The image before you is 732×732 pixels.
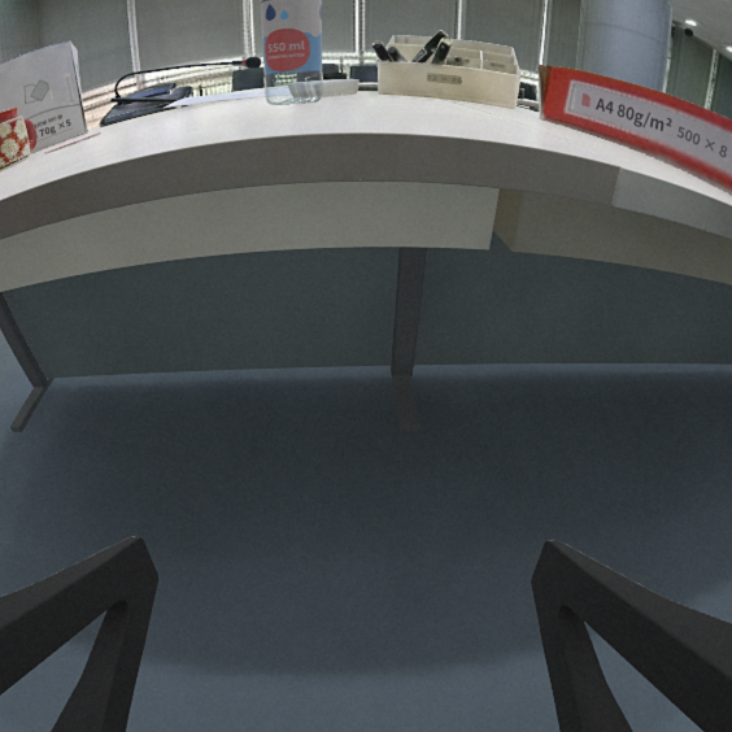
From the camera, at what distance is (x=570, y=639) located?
0.200 feet

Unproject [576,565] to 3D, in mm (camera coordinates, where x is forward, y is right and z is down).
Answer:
(62, 40, 36)

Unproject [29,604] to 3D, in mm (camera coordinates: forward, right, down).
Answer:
(38, -51, 35)

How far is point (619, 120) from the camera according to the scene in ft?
1.03

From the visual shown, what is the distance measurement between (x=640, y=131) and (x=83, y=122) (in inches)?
37.13

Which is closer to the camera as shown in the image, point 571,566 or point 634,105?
point 571,566

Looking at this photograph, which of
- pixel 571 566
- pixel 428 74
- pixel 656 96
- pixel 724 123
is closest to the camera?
pixel 571 566

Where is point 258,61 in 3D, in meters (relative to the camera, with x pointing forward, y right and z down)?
(0.676, -0.222, -0.655)

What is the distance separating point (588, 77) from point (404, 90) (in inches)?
12.12

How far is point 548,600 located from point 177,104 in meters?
0.84

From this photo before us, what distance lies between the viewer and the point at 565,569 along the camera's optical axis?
6.6 cm

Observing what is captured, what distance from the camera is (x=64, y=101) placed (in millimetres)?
532

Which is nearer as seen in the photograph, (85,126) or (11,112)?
(11,112)

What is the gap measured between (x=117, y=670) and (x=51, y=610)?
0.03m

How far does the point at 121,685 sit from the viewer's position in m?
0.05

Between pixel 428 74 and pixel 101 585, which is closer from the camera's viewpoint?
pixel 101 585

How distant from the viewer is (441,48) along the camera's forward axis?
0.46 m

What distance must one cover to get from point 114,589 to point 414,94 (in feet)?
2.25

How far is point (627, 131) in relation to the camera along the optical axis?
12.32 inches

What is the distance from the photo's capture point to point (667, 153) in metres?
0.28

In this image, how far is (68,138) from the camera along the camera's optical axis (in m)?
0.58

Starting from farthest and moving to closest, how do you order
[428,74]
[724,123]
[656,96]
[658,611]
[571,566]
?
[428,74]
[656,96]
[724,123]
[571,566]
[658,611]
